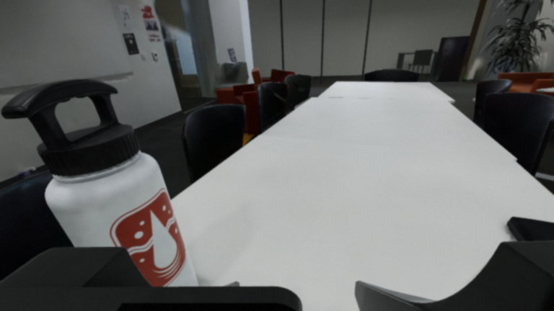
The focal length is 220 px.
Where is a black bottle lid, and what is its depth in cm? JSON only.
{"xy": [90, 152], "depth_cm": 17.4}
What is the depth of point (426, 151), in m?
0.655
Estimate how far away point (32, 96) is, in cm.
14.7
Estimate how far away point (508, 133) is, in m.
1.029
